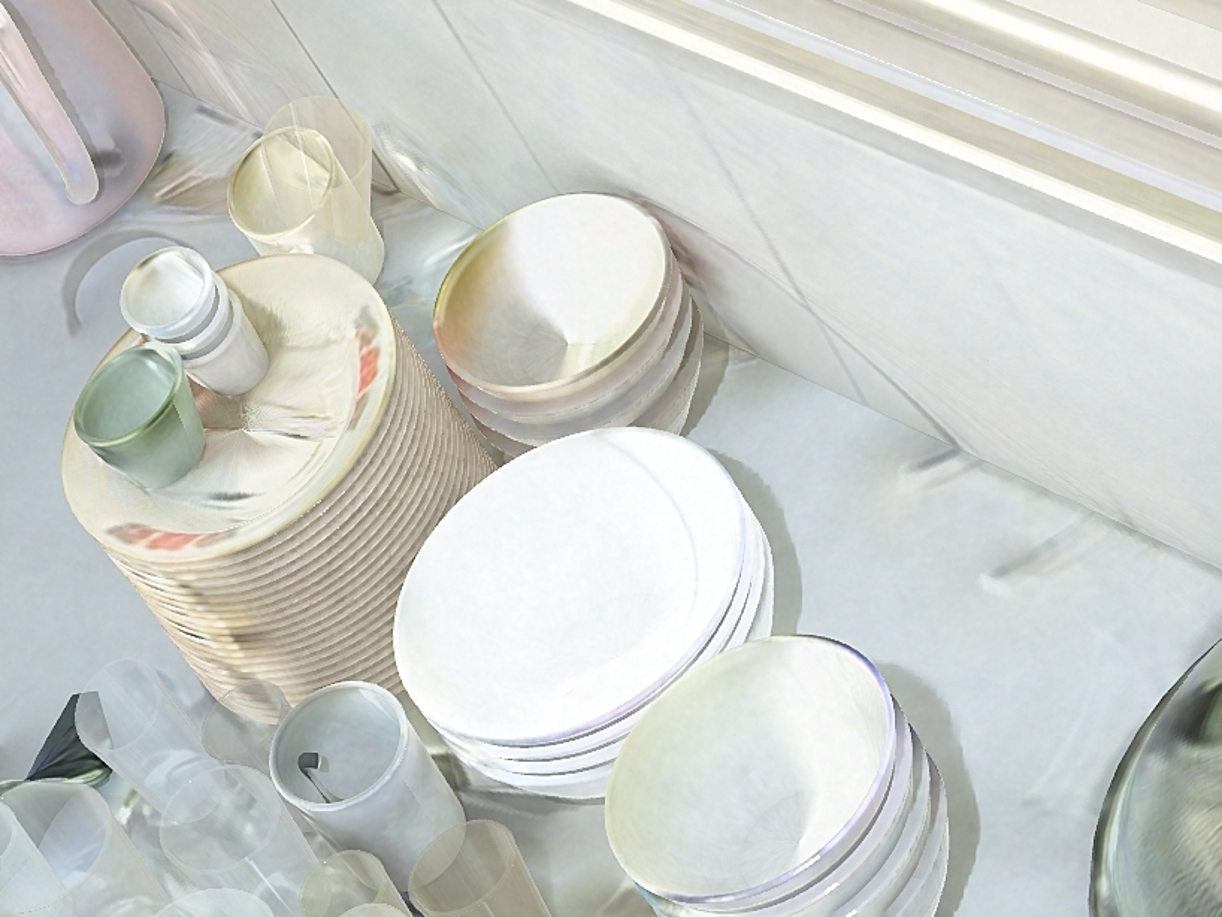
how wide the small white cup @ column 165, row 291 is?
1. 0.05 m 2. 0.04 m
1
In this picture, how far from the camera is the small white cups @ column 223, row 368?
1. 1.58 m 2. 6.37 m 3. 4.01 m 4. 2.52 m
4
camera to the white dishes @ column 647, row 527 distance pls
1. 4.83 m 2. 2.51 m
2
